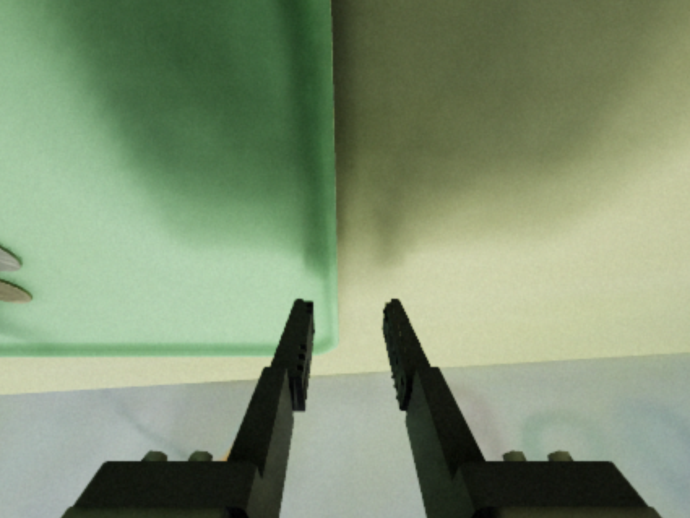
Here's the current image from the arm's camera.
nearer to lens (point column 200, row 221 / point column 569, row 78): Point column 569, row 78.
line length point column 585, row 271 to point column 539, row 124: 9.2 centimeters.
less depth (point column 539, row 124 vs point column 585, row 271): Point column 539, row 124.
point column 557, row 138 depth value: 8.1 centimeters.
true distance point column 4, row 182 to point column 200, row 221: 5.9 centimeters.
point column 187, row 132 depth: 7.4 centimeters.
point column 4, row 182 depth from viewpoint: 8.4 centimeters.
